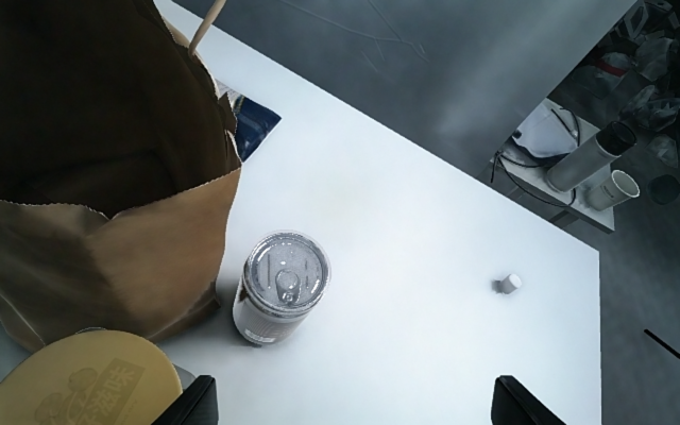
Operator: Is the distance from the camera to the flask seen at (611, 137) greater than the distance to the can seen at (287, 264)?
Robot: Yes.
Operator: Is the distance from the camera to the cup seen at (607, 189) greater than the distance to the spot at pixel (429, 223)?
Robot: Yes.
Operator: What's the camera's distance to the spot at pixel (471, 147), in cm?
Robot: 85.0 centimeters.
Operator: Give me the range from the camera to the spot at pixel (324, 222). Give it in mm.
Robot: 484 millimeters.
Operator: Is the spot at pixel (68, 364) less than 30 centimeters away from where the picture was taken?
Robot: Yes.
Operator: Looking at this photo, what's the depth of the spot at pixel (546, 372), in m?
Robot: 0.473 meters.
